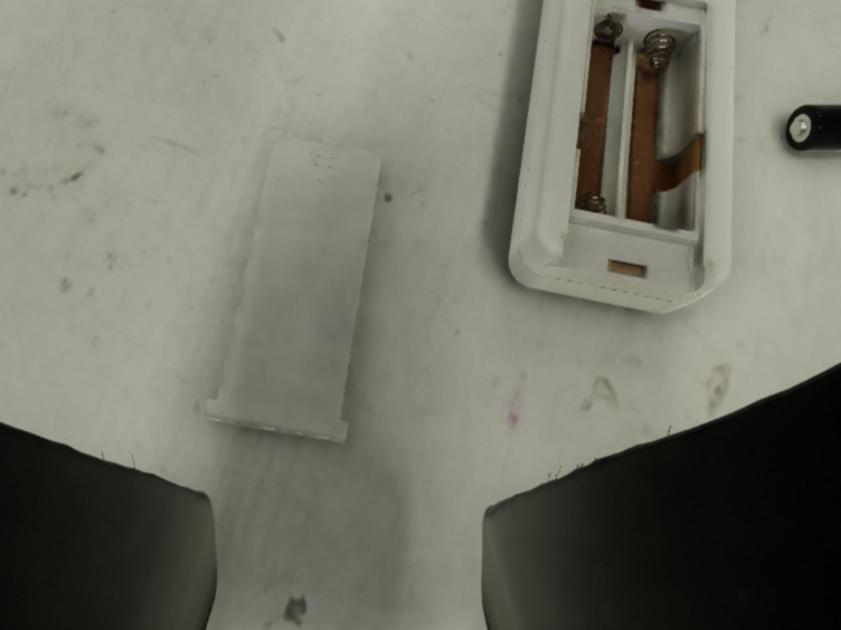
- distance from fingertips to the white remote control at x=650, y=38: 113 millimetres
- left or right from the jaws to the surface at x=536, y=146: Right
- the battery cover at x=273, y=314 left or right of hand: Left
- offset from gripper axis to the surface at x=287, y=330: 12 millimetres to the left; 2 millimetres up
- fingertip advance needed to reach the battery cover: 50 millimetres
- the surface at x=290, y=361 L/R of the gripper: Left
